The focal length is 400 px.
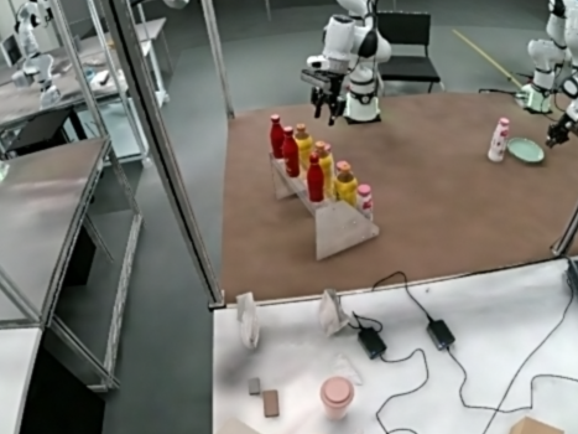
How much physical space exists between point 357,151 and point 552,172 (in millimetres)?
915

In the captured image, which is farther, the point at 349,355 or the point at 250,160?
the point at 250,160

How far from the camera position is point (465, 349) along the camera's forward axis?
1.048 metres

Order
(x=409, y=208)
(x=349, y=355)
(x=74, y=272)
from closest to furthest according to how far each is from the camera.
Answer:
(x=349, y=355)
(x=409, y=208)
(x=74, y=272)

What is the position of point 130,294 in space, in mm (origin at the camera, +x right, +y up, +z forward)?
(-911, -442, 2174)

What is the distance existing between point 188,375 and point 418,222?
1262 millimetres

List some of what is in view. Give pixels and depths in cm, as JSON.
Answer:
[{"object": "bottle rack", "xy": [343, 234], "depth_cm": 129.7}, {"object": "empty chair", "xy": [396, 65], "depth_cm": 296.2}]

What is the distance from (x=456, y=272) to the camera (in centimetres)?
123.6

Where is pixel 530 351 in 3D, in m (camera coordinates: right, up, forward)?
(0.725, -0.384, 1.010)

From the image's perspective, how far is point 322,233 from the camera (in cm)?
124.6

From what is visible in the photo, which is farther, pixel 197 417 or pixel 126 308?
pixel 126 308

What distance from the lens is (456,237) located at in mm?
1343

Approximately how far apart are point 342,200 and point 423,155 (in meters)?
0.679

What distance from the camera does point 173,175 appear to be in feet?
2.857

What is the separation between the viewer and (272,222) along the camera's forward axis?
57.83 inches

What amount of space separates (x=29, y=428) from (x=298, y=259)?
1142 mm

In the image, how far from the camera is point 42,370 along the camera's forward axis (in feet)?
4.115

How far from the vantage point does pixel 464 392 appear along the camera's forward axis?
95.6cm
